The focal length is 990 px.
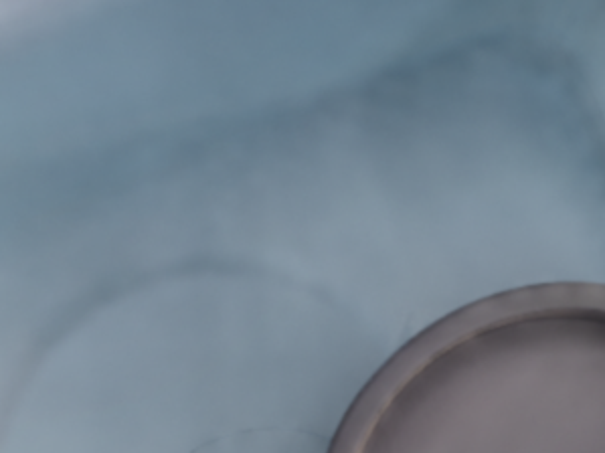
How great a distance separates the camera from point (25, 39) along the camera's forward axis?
0.146m

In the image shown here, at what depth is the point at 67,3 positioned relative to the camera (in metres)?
0.144

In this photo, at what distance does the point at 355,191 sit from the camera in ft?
0.621

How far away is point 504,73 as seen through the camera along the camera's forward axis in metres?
0.190

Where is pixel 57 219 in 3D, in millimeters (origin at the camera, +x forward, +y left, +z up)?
(187, 45, 1)

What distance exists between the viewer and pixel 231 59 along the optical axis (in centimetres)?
16.8

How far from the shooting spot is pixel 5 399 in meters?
0.189

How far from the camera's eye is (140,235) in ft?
0.624

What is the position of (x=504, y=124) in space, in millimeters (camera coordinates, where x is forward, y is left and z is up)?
(189, -38, 19)

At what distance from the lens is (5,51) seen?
0.483 feet

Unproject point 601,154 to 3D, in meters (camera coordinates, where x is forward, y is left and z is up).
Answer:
(0.186, -0.056, 0.014)

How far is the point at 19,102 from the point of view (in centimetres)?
15.9
